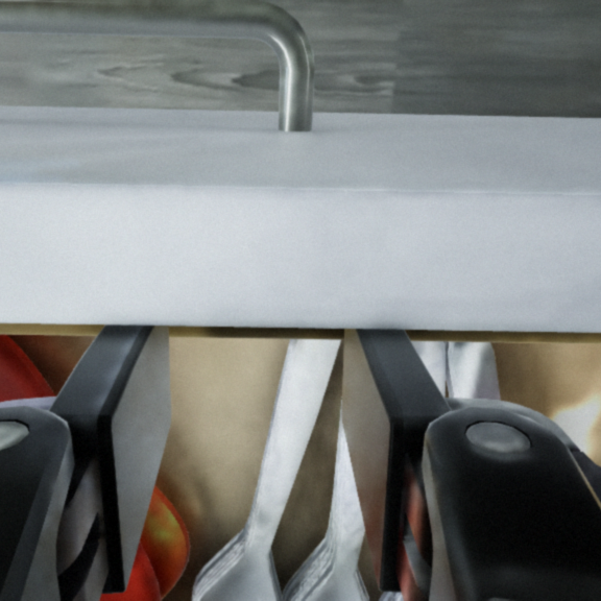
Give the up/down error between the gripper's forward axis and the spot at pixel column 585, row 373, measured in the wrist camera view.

Nudge it 4.4 centimetres down.

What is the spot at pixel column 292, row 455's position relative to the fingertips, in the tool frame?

Approximately 1.0 centimetres to the right, 6.3 centimetres down and 6.8 centimetres forward.

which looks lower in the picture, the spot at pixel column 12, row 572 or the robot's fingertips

The spot at pixel column 12, row 572 is lower in the picture.

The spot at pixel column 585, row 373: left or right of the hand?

Right, as far as I can tell.

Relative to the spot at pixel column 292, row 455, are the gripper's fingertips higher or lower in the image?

The gripper's fingertips are higher in the image.

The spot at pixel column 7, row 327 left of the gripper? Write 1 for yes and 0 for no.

1

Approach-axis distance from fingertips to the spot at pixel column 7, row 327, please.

Still 0.7 centimetres.

